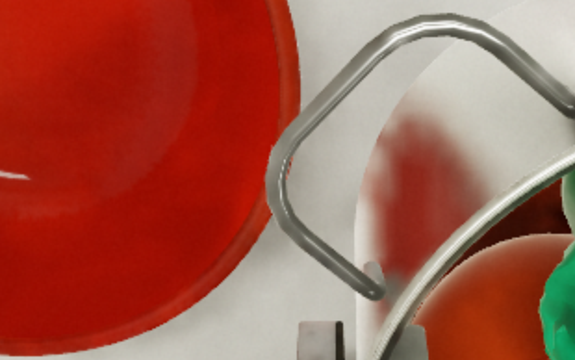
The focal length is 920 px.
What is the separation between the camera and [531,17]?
0.138 m

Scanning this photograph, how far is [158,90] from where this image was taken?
0.937 ft

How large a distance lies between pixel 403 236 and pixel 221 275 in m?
0.141

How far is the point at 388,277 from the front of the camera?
0.112 m

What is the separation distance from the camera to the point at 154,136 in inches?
11.39

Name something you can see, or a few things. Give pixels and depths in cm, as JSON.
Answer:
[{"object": "small silver metal pot", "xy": [505, 104], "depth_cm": 11.4}]

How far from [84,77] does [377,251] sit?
7.24 inches

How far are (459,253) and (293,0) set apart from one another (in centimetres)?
19.3

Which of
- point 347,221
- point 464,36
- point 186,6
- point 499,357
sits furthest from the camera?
point 347,221

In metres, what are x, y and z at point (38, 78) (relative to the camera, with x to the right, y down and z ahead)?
(-0.076, -0.031, 0.288)

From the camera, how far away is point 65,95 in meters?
0.290

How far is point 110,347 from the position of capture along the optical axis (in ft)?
1.085

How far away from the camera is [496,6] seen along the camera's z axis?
27.4 cm

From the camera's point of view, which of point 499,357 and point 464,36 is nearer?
point 464,36

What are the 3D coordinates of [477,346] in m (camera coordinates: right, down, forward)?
(0.026, 0.023, 0.126)

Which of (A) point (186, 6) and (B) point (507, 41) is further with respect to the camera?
(A) point (186, 6)

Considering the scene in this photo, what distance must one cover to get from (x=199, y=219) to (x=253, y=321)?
0.225 ft

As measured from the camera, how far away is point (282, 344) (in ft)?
1.070
